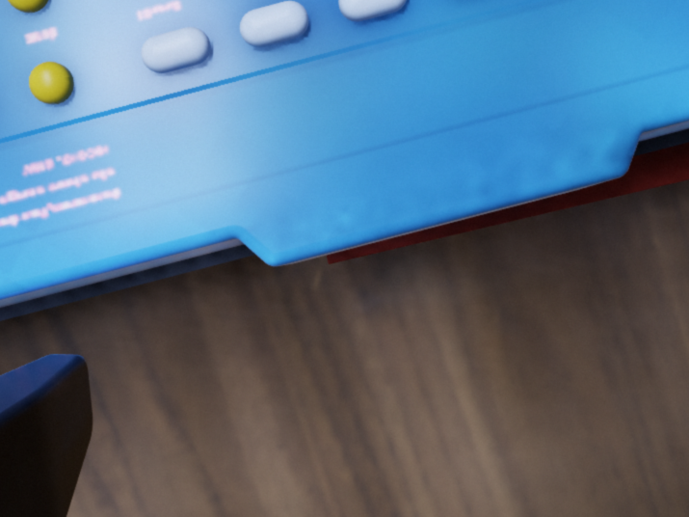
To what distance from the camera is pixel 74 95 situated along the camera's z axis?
145mm

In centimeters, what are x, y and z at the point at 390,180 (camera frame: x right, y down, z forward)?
(0.7, -1.2, 14.5)

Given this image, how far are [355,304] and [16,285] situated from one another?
102 mm

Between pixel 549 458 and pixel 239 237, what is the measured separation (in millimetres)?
127

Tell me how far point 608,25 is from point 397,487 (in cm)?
13.7

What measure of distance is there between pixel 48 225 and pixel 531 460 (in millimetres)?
145

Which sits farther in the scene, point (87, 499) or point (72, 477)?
point (87, 499)

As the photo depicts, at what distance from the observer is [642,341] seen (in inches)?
9.27

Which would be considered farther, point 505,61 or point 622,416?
point 622,416

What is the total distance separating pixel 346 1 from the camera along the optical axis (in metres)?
0.14

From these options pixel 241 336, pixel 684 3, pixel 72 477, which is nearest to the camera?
pixel 72 477

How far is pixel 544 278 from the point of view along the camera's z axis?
0.23m

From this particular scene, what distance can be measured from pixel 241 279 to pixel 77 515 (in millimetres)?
74

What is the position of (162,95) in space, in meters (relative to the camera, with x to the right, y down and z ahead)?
(-0.029, -0.026, 0.145)

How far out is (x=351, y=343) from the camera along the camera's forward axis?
23.3 centimetres

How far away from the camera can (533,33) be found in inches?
5.63

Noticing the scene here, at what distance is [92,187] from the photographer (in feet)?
0.48

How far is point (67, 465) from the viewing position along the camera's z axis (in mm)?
101

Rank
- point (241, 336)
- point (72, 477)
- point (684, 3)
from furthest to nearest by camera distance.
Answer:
point (241, 336)
point (684, 3)
point (72, 477)

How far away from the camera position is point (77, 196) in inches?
5.73

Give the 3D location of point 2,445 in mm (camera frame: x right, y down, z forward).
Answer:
(-32, 17, 86)

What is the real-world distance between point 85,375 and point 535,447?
0.16 meters
